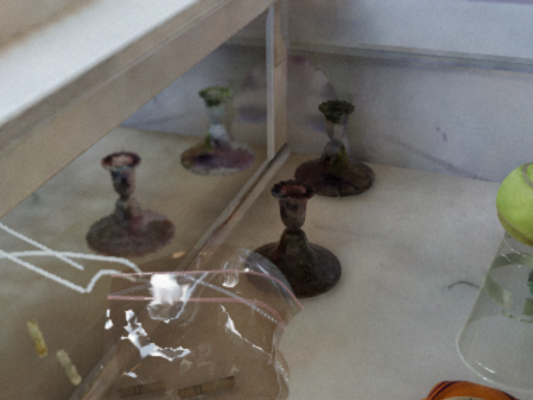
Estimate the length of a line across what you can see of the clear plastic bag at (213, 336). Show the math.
True size: about 13.3 cm
Edges: (105, 327), (278, 343)
Size in the image = sqrt((278 - 105)^2 + (343 - 327)^2) = 174 px
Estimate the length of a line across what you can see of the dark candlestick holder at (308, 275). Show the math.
True size: about 10.9 cm
Edges: (273, 186), (310, 297)
Size in the image = sqrt((310 - 273)^2 + (297 - 186)^2) = 117 px
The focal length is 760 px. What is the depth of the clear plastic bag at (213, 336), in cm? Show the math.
Distance = focal length * true size / size in the image = 760 * 13.3 / 174 = 58.1 cm
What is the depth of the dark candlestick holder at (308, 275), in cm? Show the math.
Distance = focal length * true size / size in the image = 760 * 10.9 / 117 = 70.8 cm
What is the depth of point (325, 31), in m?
0.84
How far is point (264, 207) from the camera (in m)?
0.85
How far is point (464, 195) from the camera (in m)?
0.85
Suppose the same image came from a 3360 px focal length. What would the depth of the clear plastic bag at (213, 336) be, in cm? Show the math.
Distance = focal length * true size / size in the image = 3360 * 13.3 / 174 = 256.8 cm
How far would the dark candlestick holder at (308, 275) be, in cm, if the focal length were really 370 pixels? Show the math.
Distance = focal length * true size / size in the image = 370 * 10.9 / 117 = 34.5 cm
